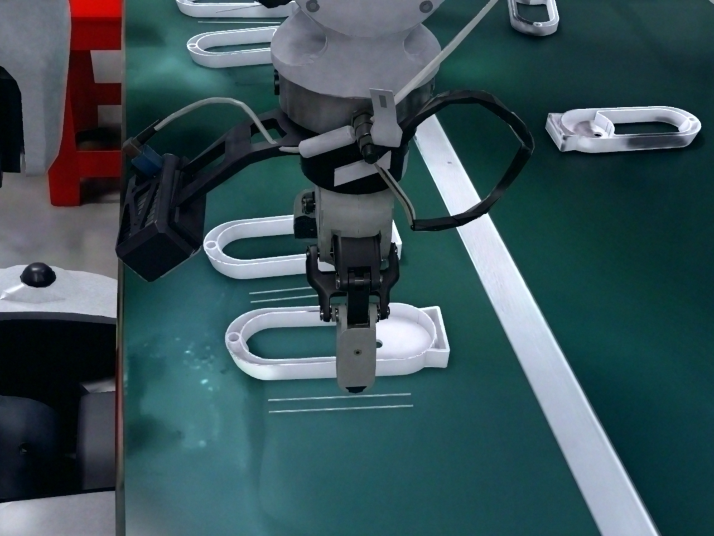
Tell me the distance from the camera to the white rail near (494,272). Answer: Roughly 727 mm.
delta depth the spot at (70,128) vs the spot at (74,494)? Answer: 849 mm farther.
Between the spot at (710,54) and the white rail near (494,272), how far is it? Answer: approx 580 mm
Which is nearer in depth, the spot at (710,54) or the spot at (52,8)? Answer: The spot at (52,8) is closer.
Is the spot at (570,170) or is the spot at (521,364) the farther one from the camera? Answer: The spot at (570,170) is farther.
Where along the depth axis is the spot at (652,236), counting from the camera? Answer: Roughly 795 mm.
